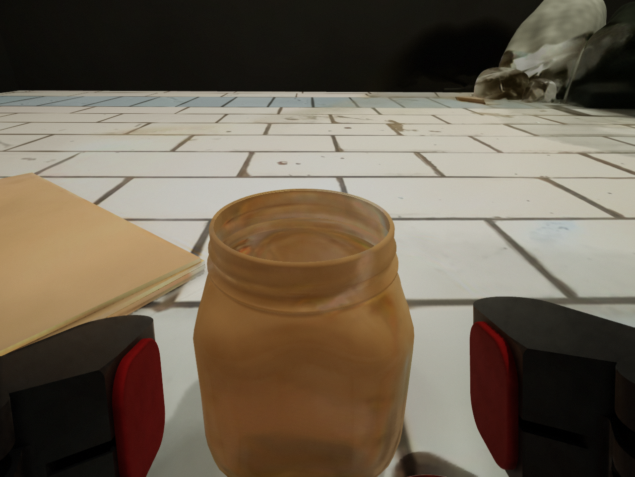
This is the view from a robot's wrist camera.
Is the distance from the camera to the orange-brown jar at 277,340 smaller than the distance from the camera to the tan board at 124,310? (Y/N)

Y

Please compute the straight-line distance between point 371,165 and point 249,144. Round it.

I'd say 0.23 meters.

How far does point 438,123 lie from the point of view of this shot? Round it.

Around 0.83 meters.

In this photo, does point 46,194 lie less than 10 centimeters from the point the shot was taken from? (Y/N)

N

